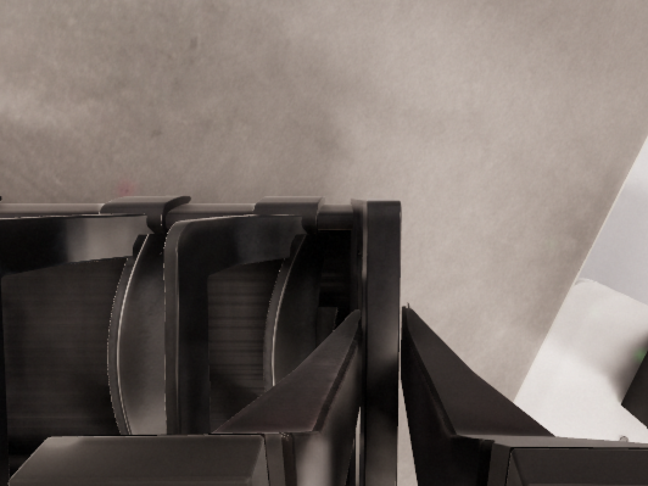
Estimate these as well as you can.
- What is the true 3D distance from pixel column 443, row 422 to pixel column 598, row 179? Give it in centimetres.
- 20.7 cm
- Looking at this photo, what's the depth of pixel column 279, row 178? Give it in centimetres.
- 23.7 cm
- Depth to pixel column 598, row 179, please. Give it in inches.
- 8.4 in
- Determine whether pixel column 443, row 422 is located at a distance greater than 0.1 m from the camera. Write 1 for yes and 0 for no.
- 0
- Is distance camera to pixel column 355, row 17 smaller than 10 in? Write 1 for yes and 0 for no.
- 1
